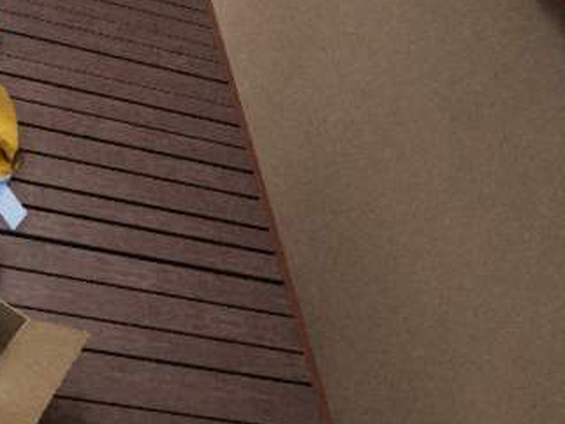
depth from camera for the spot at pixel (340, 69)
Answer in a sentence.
The z-distance from the camera to the spot at pixel (340, 69) is 2.52 m.
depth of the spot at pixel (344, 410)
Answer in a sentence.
The spot at pixel (344, 410) is at a depth of 2.16 m.
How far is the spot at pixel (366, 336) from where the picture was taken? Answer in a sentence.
The depth of the spot at pixel (366, 336) is 2.14 m.
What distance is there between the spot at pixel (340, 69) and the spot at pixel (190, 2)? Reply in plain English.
Straight-line distance, the spot at pixel (340, 69) to the spot at pixel (190, 2): 0.42 m.
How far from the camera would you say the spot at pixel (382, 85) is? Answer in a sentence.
In camera coordinates, the spot at pixel (382, 85) has a depth of 2.30 m.
